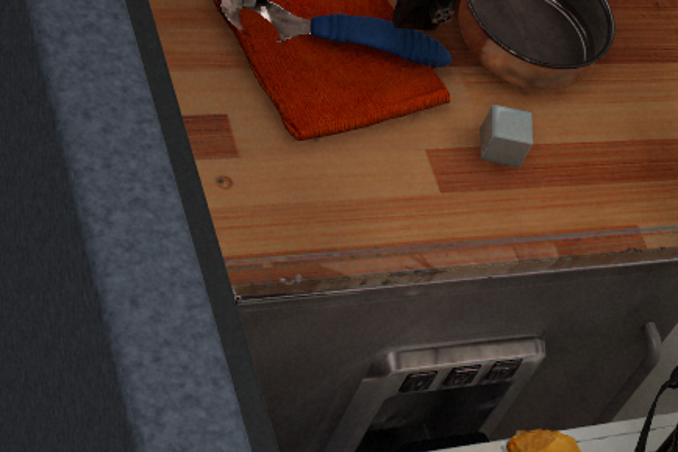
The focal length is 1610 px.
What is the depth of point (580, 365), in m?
1.105
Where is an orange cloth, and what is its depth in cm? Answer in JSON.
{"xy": [313, 68], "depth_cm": 91.3}
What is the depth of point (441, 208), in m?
0.903
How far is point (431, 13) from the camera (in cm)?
85.6
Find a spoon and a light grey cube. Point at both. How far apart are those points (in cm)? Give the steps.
Spoon: at (378, 30), depth ≈ 92.8 cm
Light grey cube: at (497, 129), depth ≈ 91.9 cm
Difference in the image plane ≈ 9.0 cm
Depth difference = 92.8 - 91.9 = 0.9 cm
Straight-line distance = sqrt(difference in the image plane^2 + depth difference^2) = sqrt(9.0^2 + 0.9^2) = 9.0 cm
